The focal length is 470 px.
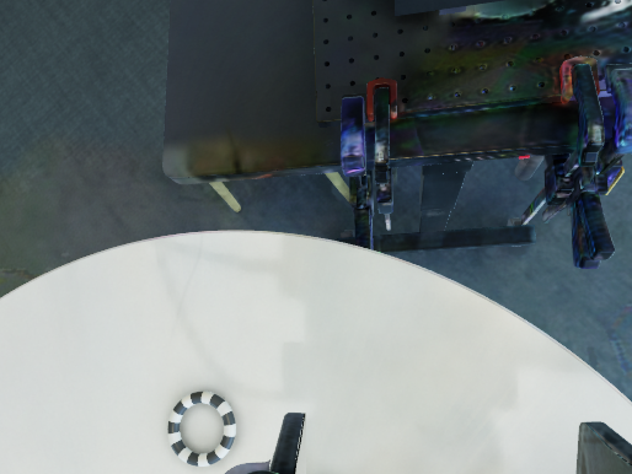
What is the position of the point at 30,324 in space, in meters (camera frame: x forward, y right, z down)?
(0.453, -0.277, 0.086)

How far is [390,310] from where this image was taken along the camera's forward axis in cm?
38.8

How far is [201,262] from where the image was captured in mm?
432

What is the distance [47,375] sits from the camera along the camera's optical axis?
43.8cm

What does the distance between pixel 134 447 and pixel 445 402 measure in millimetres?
272

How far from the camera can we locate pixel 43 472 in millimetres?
418

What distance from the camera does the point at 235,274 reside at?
42.2 cm

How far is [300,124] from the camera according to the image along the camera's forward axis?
495 mm

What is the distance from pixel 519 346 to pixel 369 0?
374mm

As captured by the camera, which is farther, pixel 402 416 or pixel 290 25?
pixel 290 25

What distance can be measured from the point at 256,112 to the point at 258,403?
0.299 metres

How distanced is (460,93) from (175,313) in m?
0.342

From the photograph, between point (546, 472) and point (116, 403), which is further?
point (116, 403)

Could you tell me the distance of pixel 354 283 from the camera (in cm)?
39.9

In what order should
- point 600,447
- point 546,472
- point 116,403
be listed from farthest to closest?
point 116,403
point 546,472
point 600,447

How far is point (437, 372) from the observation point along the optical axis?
14.56 inches

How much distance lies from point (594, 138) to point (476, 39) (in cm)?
15.2

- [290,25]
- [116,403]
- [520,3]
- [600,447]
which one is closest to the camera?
[600,447]

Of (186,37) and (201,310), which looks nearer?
(201,310)

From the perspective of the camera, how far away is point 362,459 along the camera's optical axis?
36.7 centimetres

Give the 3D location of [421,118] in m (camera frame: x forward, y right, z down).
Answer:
(0.472, 0.105, -0.118)

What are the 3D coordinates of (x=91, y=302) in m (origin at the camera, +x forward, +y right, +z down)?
(0.445, -0.213, 0.063)

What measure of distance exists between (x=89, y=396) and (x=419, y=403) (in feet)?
0.974
